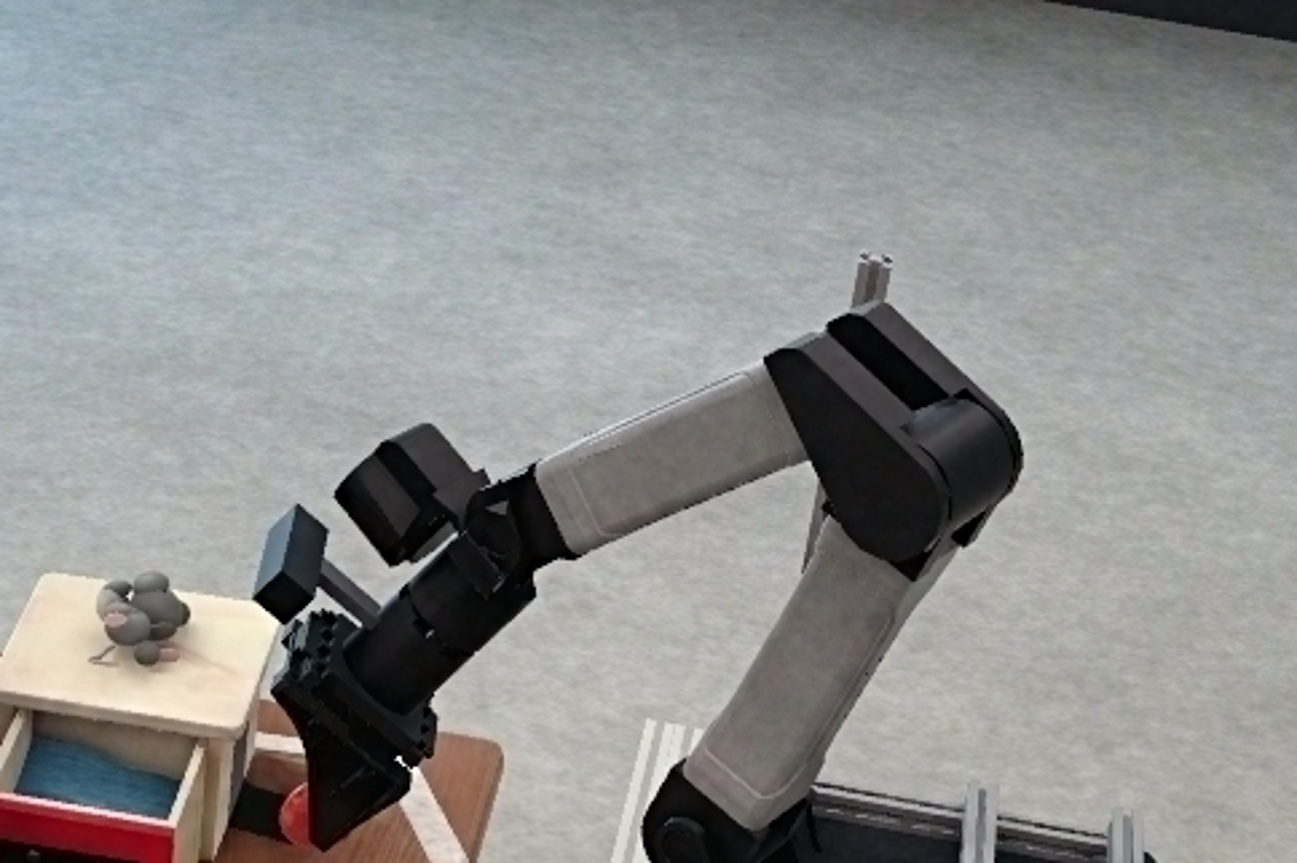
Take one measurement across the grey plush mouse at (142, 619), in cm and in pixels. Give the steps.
Physical span ≈ 5.8 cm
Edge pixels: (137, 664), (149, 570)
Span in the image = √((149 - 137)² + (664 - 570)²) = 95 px
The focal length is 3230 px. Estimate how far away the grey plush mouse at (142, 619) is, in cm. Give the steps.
Distance = focal length × physical span / span in the image = 3230 × 5.8 / 95 = 197.2 cm
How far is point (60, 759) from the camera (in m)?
1.913
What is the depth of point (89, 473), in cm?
380.7
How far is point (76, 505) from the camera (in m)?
3.734
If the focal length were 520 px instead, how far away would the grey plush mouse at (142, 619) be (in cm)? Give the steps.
Distance = focal length × physical span / span in the image = 520 × 5.8 / 95 = 31.7 cm
